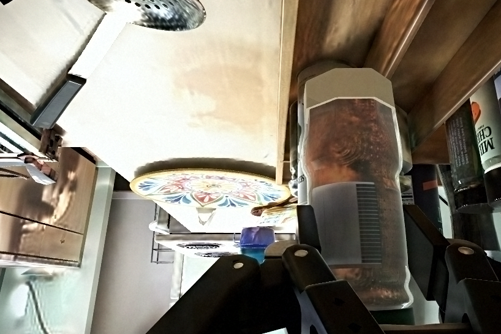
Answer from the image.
Q: Is the slotted spoon at (183, 16) still farther away than 7.6 in along the line the tool tip is pointing? Reply YES or NO.
A: NO
Q: For alignment with the slotted spoon at (183, 16), how should the TCP move sideways and vertically in the tool frame? (in inches) Tell me briefly.
A: Roughly 3.5 in to the left and 3.6 in up.
